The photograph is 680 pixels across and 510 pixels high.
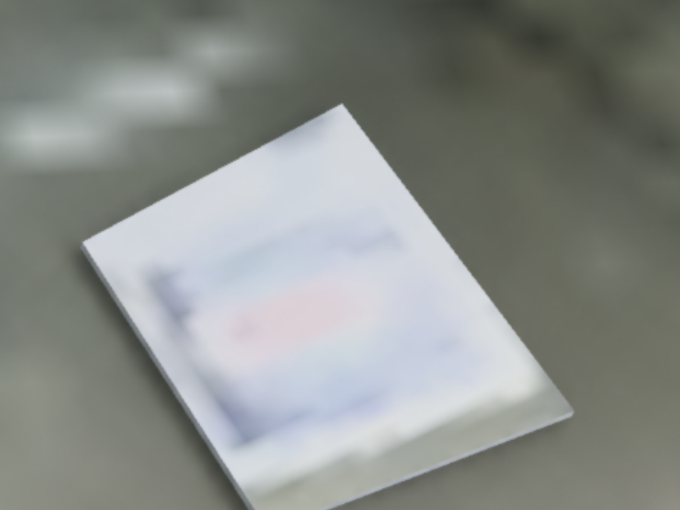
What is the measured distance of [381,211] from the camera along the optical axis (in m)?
0.544

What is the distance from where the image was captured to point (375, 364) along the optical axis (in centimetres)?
52.9

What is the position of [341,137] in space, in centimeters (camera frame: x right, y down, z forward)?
(0.0, -1.7, 54.9)

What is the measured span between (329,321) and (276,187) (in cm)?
2.2

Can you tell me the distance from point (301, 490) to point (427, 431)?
0.068ft

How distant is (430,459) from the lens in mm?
522

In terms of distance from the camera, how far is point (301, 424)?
52.1 cm

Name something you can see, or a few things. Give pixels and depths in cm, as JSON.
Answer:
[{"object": "flat rectangular card", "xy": [304, 311], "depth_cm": 53.1}]

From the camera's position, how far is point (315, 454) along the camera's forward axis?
1.701 feet

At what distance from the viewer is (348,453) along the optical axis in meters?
0.520

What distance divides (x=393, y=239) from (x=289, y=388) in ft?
0.099

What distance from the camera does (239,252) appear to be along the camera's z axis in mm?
534

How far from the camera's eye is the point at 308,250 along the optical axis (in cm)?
53.7

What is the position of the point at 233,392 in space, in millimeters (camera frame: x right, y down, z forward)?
(-14, 18, 521)

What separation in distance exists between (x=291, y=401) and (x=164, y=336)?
0.063ft
